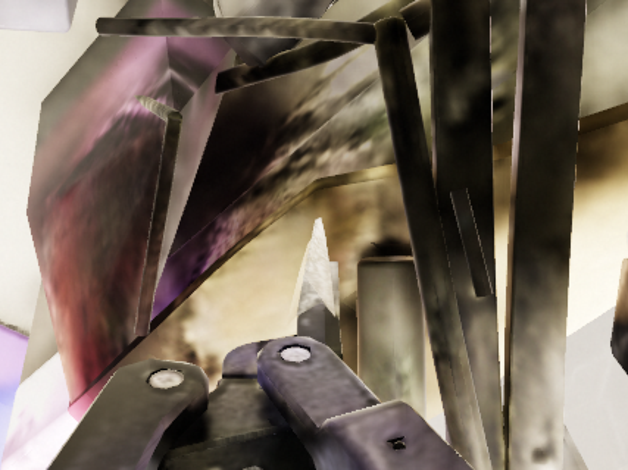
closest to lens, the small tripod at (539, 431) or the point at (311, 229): the small tripod at (539, 431)
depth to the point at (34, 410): 281 mm
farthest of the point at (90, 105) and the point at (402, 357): the point at (90, 105)
